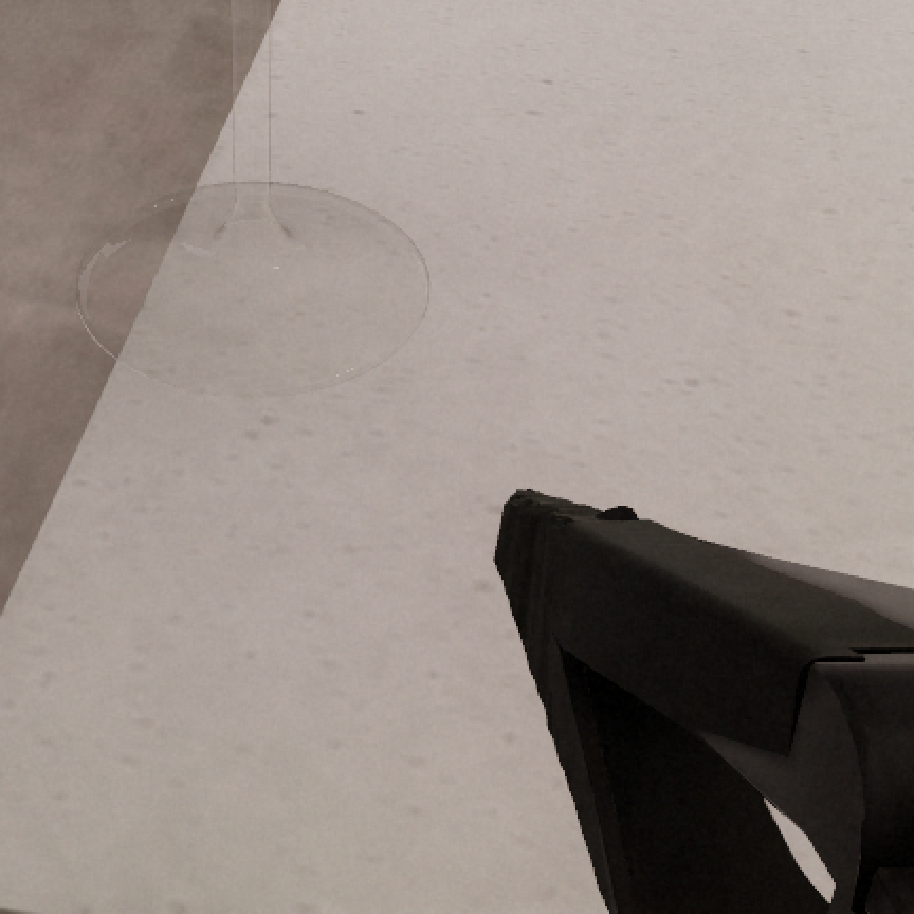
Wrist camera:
From the camera's perspective on the wrist, up or down to point at the surface at (477, 860)? Reply in plain English.
Per the wrist feed, pointing the jaws at the surface at (477, 860) needs a move down.
Does the surface at (857, 328) lie closer than 100 millimeters to the tips of the claw?
No.
How far does the TCP still need to travel forward to reach the level of the wine glass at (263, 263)? Reply in plain English.
Along the gripper's pointing direction, the wine glass lies ahead of the fingertips by 131 millimeters.
